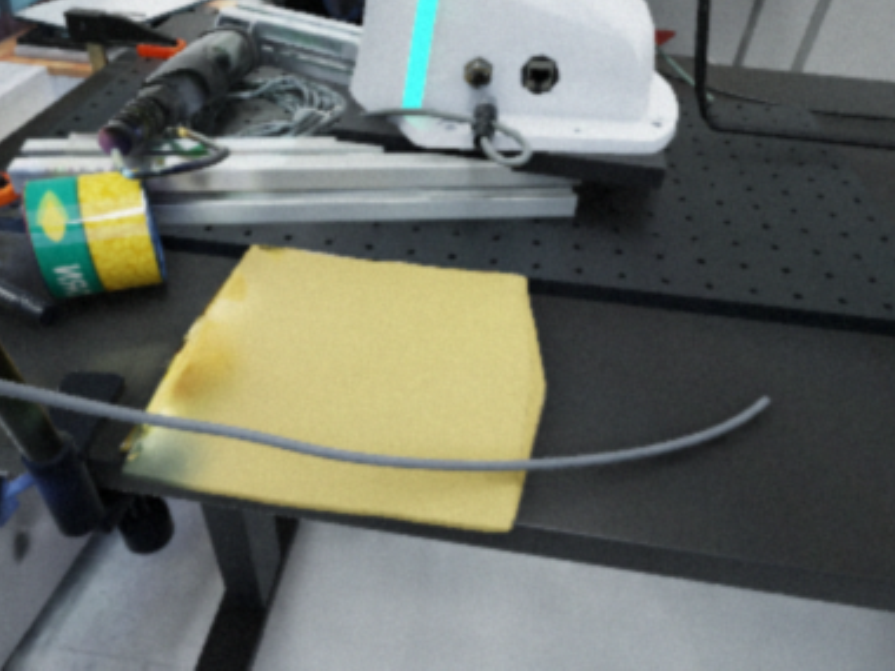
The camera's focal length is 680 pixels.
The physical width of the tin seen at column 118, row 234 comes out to 6.4 cm.
